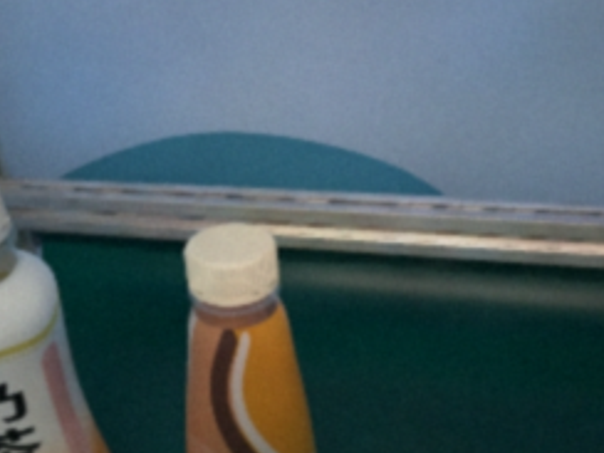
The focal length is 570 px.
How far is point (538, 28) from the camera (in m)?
0.333
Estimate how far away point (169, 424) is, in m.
0.336
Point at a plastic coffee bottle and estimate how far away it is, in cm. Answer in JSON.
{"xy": [253, 419], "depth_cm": 19.9}
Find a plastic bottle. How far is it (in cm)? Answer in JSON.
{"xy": [8, 399], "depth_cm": 19.2}
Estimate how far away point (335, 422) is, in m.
0.332
